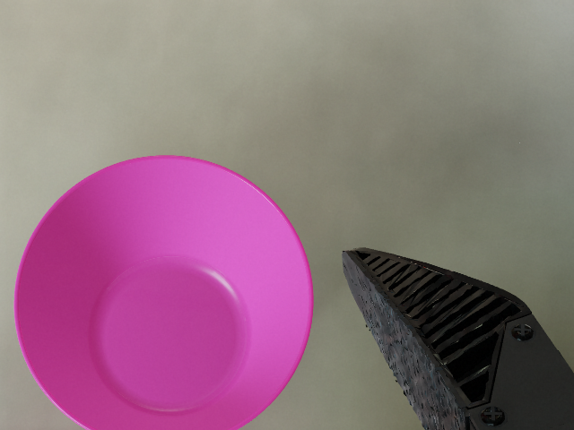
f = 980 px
the point at (x=562, y=393)-the point at (x=413, y=277) closer to camera:
the point at (x=562, y=393)
the point at (x=480, y=287)-the pink plastic cup at (x=104, y=307) closer to camera:
the point at (x=480, y=287)
depth at the point at (x=544, y=339):
20.8cm
measured depth of the point at (x=419, y=399):
22.2cm
depth to the point at (x=477, y=368):
21.2cm
